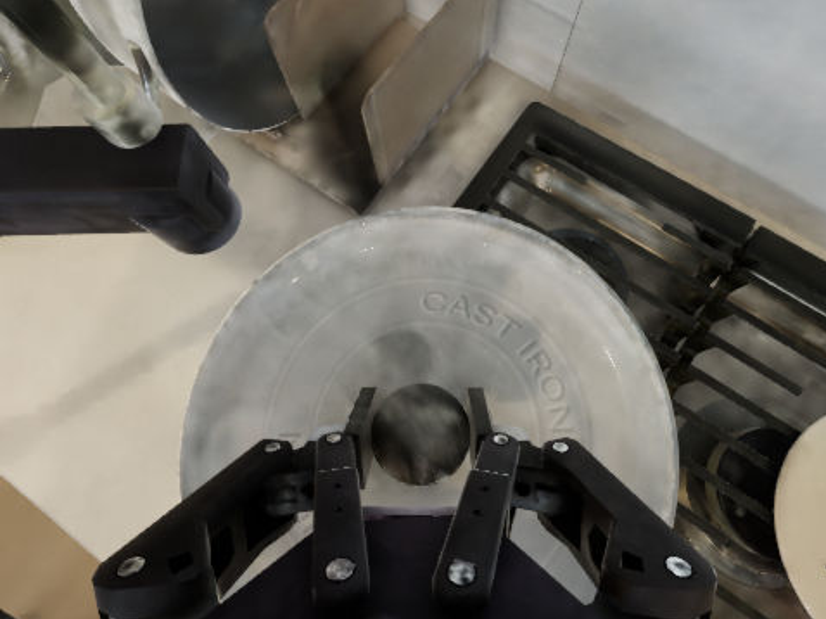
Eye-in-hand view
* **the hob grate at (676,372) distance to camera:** 40.6 cm
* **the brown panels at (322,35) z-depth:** 45.2 cm
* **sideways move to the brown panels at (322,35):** 10.8 cm to the left
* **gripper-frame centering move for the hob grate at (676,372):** 21.4 cm to the right and 7.3 cm down
